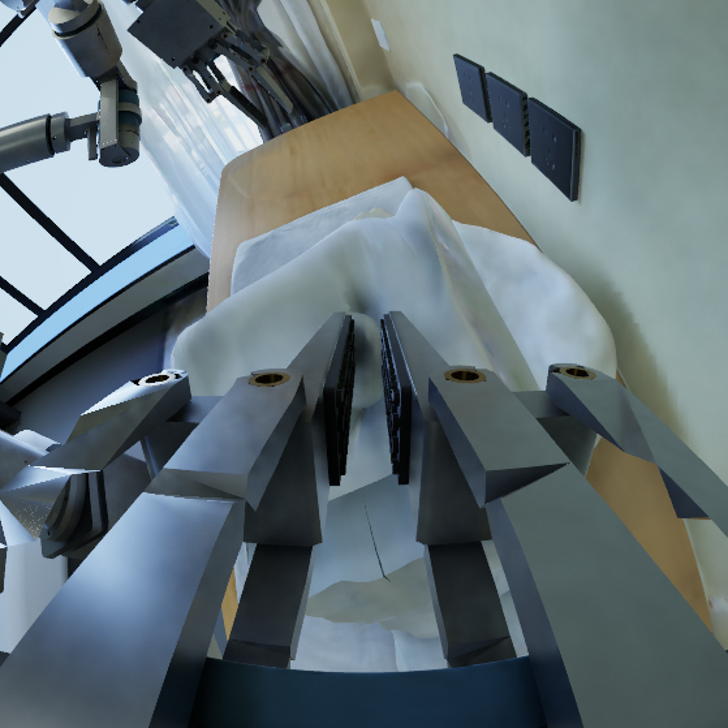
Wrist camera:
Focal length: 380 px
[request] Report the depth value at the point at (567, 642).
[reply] 0.013 m
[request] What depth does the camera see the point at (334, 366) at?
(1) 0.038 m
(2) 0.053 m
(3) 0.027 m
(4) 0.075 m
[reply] 4
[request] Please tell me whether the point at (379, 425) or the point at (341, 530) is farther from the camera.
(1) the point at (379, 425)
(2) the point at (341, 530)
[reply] 2
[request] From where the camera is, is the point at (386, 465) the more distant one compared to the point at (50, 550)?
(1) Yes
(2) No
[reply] 2
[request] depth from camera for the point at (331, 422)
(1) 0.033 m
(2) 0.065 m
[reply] 2
